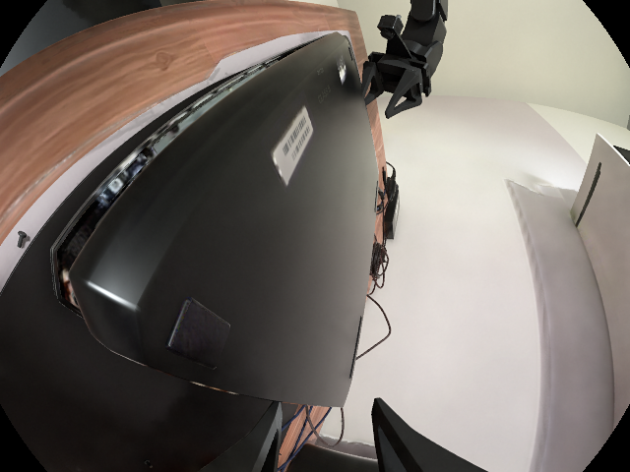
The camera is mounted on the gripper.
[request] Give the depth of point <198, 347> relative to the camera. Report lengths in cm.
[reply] 5.4 centimeters.
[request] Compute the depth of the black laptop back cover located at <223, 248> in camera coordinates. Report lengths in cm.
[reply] 6.8 centimeters.
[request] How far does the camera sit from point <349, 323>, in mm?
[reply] 210 millimeters.
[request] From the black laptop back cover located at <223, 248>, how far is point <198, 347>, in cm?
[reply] 2.9 centimeters.
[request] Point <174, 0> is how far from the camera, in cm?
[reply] 62.0 centimeters.
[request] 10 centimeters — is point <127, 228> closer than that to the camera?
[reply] Yes.
